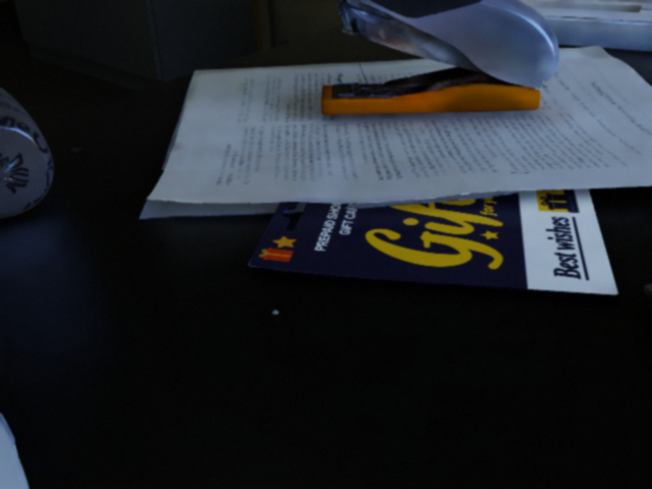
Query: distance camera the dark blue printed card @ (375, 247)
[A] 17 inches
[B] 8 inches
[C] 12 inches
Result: [C]
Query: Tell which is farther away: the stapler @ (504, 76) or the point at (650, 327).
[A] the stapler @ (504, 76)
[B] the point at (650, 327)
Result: [A]
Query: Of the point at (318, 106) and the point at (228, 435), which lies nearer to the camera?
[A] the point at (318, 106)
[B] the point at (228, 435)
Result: [B]
